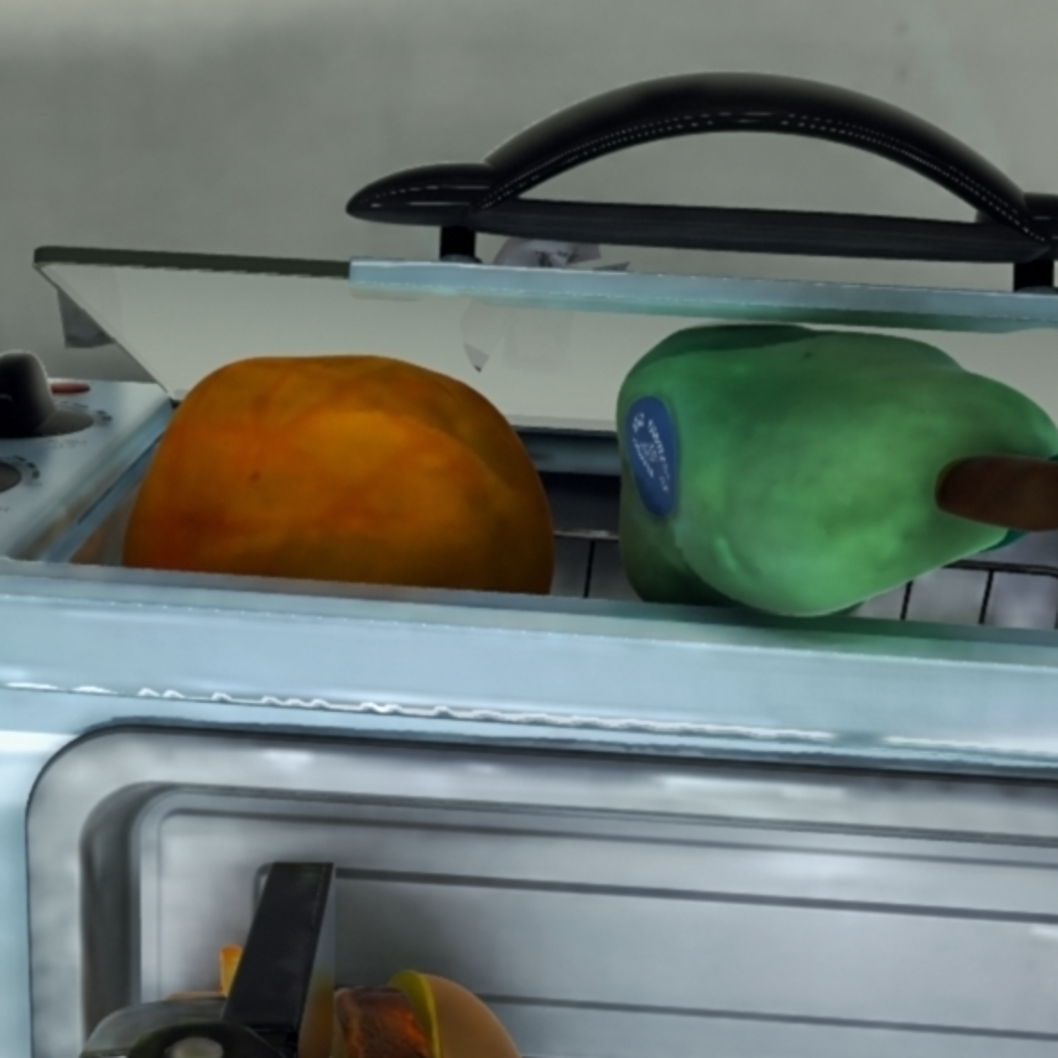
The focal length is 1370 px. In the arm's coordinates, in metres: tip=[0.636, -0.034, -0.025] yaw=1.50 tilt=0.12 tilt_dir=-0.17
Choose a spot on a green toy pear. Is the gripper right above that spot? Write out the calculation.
Green toy pear: pixel (727, 461)
Where the gripper would land: (641, 709)
Offset right in the picture ≈ 0.011 m
Offset up in the picture ≈ 0.040 m
Picture right, in the arm's axes = (cos(yaw), sin(yaw)) = (cos(1.50), sin(1.50)) = (0.071, 0.997)
Picture up, in the arm's axes = (-sin(yaw), cos(yaw)) = (-0.997, 0.071)
Move = offset right × picture right + offset up × picture up = 0.011 × (0.071, 0.997) + 0.040 × (-0.997, 0.071) = (-0.039, 0.014) m
Target = tip + move = (0.636, -0.034) + (-0.039, 0.014) = (0.597, -0.020) m
Length of the move = √((-0.039)² + 0.014²) = 0.041 m
Lined up (within 0.02 m)? 0.041 ≥ 0.02, so no
